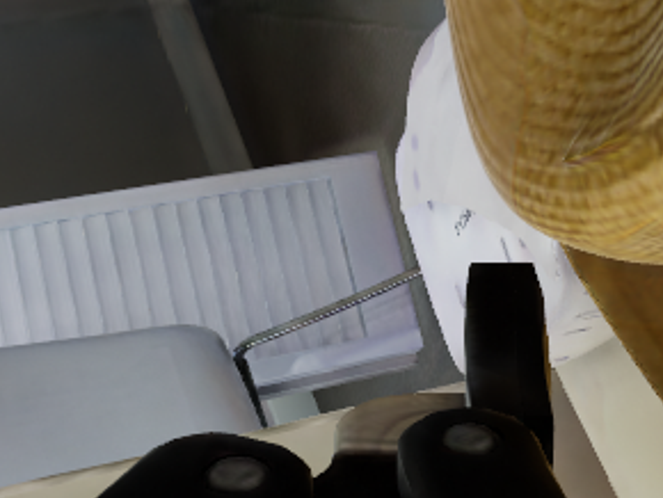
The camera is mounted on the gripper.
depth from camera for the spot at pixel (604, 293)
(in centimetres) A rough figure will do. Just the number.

45

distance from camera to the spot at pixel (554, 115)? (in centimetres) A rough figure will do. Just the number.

32

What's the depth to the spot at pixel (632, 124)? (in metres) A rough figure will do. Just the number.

0.29

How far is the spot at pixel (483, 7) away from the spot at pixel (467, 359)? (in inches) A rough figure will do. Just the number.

8

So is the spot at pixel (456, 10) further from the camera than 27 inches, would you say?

No.

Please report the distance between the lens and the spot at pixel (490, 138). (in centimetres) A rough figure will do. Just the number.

34

